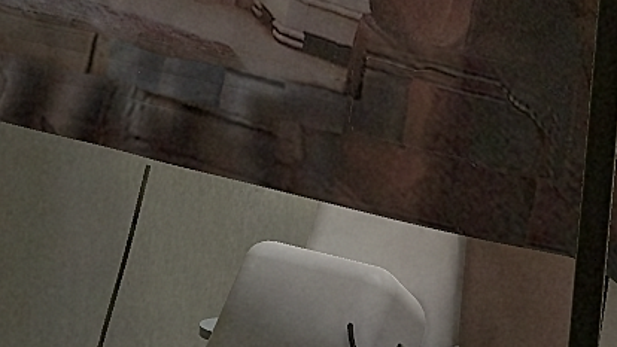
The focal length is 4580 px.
Operator: the camera and the point at 201,218 less than 400 cm apart?
Robot: no
Operator: For this image, determine the depth of the point at 128,304. Give it in centimetres. A rough figure will do.
Robot: Its depth is about 610 cm.
Operator: Let me know the depth of the point at 227,228. Give it in centimetres. A rough figure will do.
Robot: Close to 624 cm.
Operator: Given the point at 102,198 and the point at 328,337, return the one farther from the camera.
Robot: I'd go with the point at 102,198.
Operator: Is the point at 415,240 less than 1000 cm away from where the picture was taken?
Robot: yes
Operator: Report the depth value at the point at 60,338. Give it in centimetres. A rough figure will do.
Robot: About 599 cm from the camera.
Operator: Any idea how far the point at 227,228 is from the point at 102,198 (centimetres)? A rough figure will do.
Robot: About 29 cm, straight-line.
